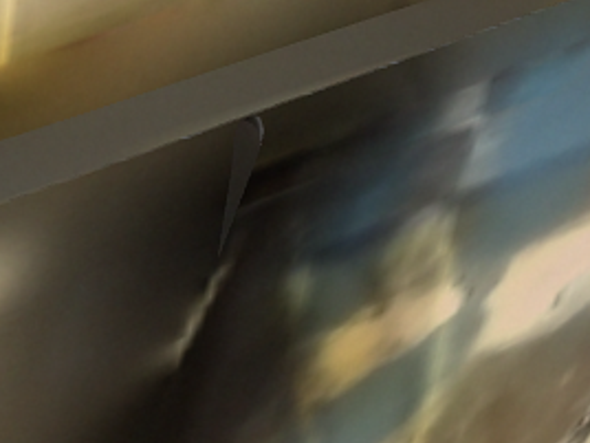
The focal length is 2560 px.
Relative to the camera, the long narrow strip at column 342, row 60 sits at a depth of 65.0 cm.
Taking depth into account, the spot at pixel column 430, row 40 and the long narrow strip at column 342, row 60 are 2.9 cm apart.
Relative to the camera, the spot at pixel column 430, row 40 sits at a depth of 66.7 cm.
